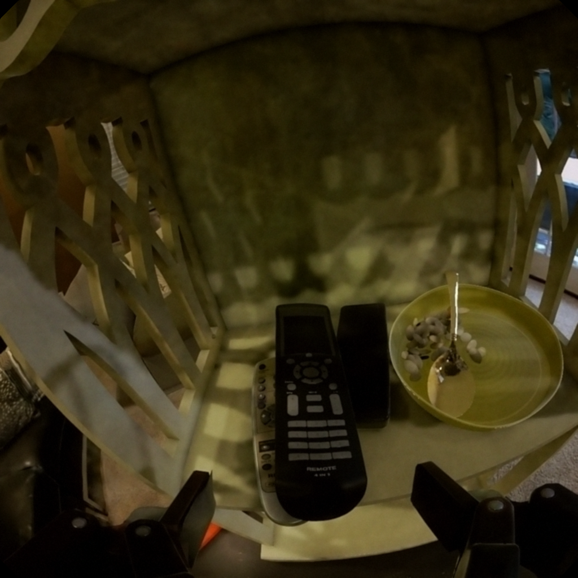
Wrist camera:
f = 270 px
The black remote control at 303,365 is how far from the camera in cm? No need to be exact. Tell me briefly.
The depth is 21 centimeters.
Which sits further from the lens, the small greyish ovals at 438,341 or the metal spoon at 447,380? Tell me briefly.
That would be the small greyish ovals.
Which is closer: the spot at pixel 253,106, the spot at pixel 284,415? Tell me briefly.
The nearer one is the spot at pixel 284,415.
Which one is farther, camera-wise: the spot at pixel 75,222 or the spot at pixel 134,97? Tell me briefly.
The spot at pixel 134,97, by depth.
